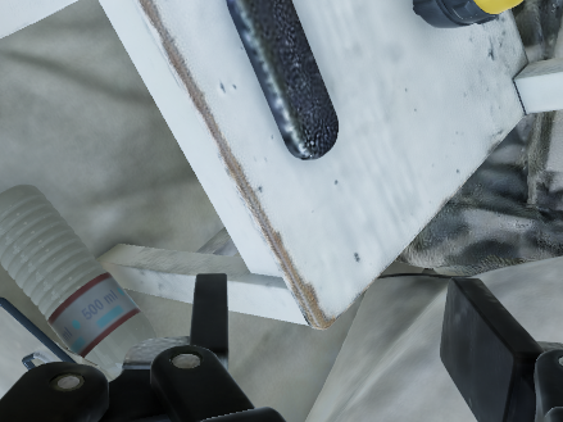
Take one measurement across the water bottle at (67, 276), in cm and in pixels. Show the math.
Physical size ~ 5.8 cm
Edge pixels: (34, 304), (93, 255)
Apparent size = sqrt((93 - 34)**2 + (304 - 255)**2) = 77 px
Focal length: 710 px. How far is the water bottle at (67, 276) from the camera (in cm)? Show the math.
Distance from the camera = focal length * physical size / apparent size = 710 * 5.8 / 77 = 53.5 cm
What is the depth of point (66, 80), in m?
0.605
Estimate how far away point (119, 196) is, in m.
0.631
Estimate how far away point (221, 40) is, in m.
0.379
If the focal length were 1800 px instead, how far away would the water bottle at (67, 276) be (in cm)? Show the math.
Distance from the camera = focal length * physical size / apparent size = 1800 * 5.8 / 77 = 135.6 cm
